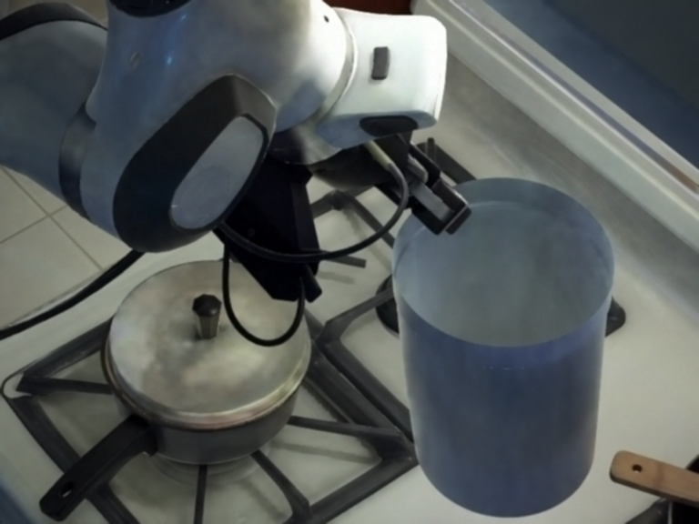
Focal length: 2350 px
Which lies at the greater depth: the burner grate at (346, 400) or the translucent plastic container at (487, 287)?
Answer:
the burner grate
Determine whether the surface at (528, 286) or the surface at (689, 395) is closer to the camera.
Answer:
the surface at (528, 286)
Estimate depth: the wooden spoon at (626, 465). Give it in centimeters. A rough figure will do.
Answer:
169 centimeters
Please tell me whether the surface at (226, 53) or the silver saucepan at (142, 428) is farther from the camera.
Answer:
the silver saucepan at (142, 428)
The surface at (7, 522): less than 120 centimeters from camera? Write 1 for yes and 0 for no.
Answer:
0
